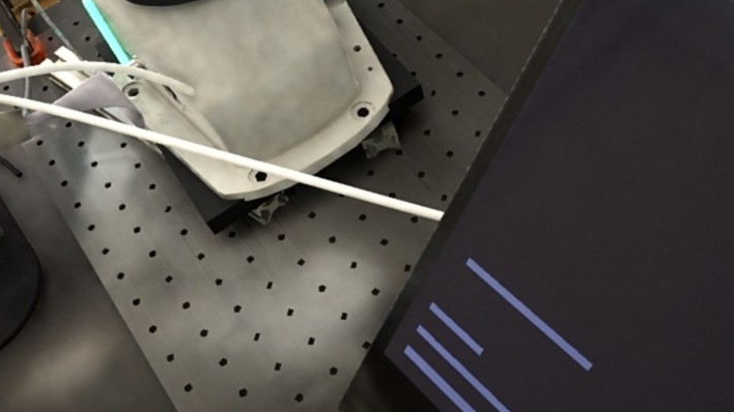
farther from lens, the clamp located at (9, 28) or pixel (574, 392): The clamp located at (9, 28).
depth to pixel (574, 240): 281 millimetres.
pixel (288, 374) depth from viewpoint: 503 millimetres.
pixel (532, 398) depth (from camera): 299 millimetres.
depth at pixel (47, 289): 585 millimetres.
pixel (466, 380) depth (from camera): 318 millimetres.
pixel (370, 144) distance from viewpoint: 563 millimetres.
